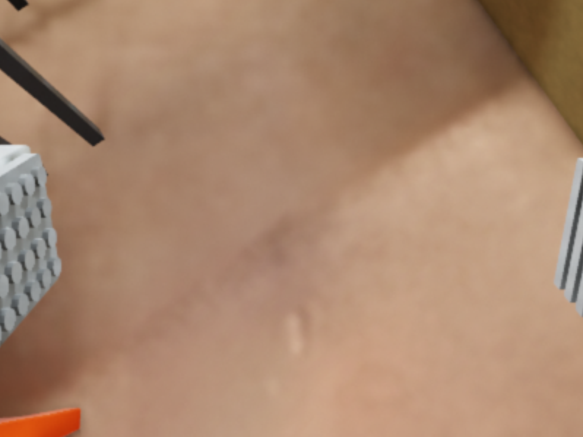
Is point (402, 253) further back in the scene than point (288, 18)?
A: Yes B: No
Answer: B
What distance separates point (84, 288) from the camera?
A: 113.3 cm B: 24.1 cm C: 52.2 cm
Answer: A
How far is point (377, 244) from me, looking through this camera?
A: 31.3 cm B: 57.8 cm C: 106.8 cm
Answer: C
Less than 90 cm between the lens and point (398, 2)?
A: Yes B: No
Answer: B
